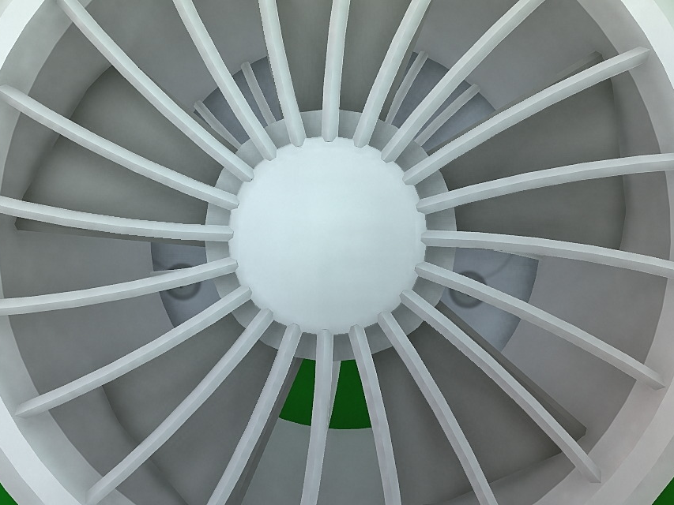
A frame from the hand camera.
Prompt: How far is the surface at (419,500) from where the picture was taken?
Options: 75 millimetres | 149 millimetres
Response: 75 millimetres

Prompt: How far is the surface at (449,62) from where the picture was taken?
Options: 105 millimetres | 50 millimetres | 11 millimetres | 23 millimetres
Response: 105 millimetres

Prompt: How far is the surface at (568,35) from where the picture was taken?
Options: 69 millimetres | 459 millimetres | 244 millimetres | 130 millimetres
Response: 69 millimetres

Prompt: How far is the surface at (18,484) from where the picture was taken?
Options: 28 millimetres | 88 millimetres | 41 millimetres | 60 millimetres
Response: 60 millimetres

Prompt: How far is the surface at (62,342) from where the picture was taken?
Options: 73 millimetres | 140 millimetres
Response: 73 millimetres

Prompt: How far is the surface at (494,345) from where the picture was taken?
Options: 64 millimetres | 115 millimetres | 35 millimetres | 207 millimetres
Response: 115 millimetres

